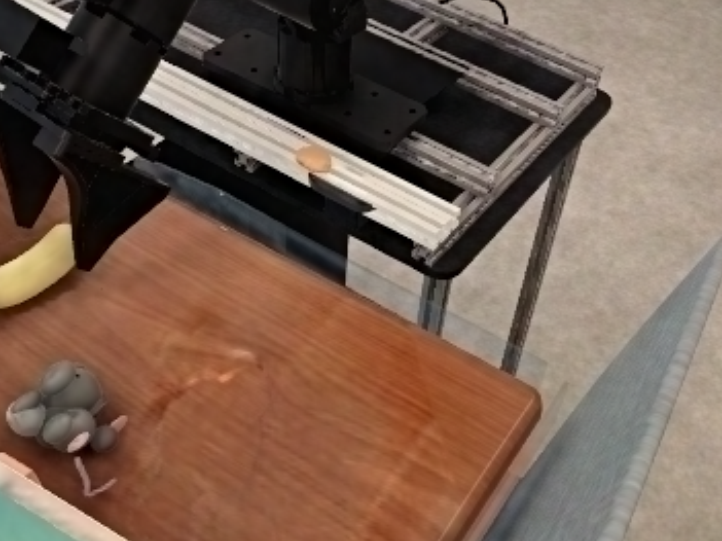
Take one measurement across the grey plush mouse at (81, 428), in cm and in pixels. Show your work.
Physical size ≈ 5.3 cm
Endpoints: (39, 388), (106, 452)
Size in the image = √((106 - 39)² + (452 - 388)²) = 93 px
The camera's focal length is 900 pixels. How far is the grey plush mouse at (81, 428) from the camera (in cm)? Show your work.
Distance from the camera = focal length × physical size / size in the image = 900 × 5.3 / 93 = 51.3 cm
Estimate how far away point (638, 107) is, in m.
2.154
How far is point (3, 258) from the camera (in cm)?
63.0
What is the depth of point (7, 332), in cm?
58.5
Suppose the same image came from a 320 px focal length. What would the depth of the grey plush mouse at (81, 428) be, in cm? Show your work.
Distance from the camera = focal length × physical size / size in the image = 320 × 5.3 / 93 = 18.2 cm
